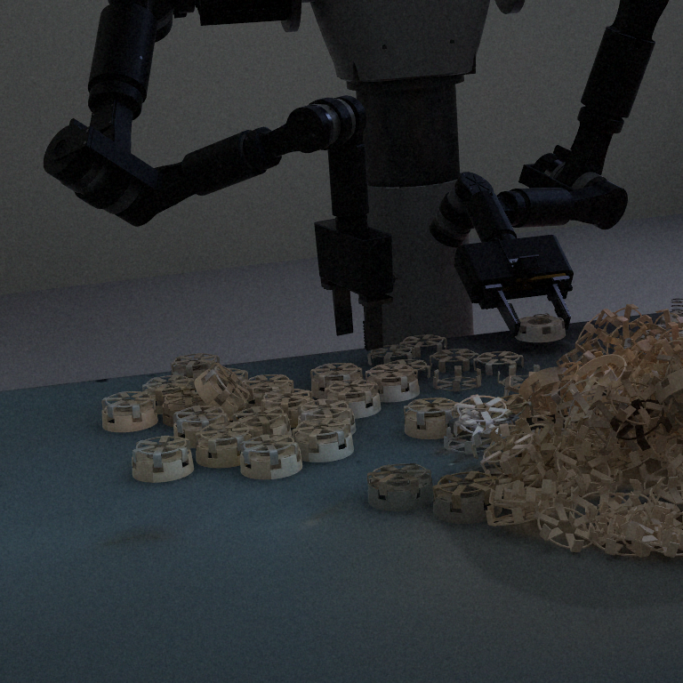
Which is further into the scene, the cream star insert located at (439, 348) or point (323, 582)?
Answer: the cream star insert located at (439, 348)
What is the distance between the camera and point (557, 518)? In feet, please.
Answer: 4.6 feet
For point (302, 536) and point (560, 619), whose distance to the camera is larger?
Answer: point (302, 536)
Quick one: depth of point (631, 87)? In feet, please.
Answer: 7.7 feet
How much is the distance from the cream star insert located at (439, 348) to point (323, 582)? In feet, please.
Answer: 2.3 feet
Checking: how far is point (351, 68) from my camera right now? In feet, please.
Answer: 7.4 feet
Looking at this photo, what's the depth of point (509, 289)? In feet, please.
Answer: 6.5 feet
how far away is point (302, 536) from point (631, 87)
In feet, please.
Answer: 4.0 feet
